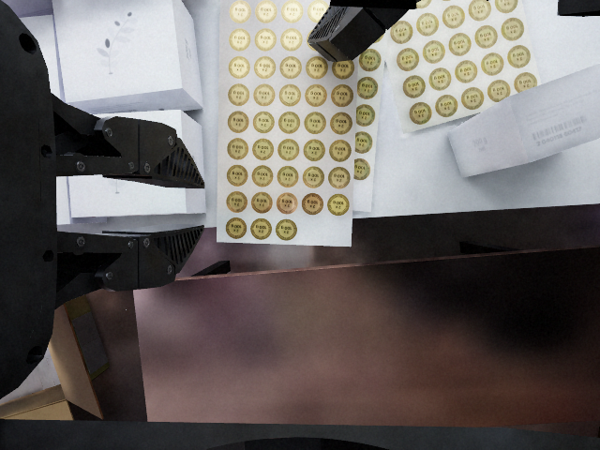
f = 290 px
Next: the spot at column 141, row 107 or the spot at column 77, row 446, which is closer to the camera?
the spot at column 77, row 446
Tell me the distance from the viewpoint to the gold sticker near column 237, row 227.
28.8 centimetres
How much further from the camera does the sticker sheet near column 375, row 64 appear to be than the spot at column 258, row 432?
26.2 centimetres
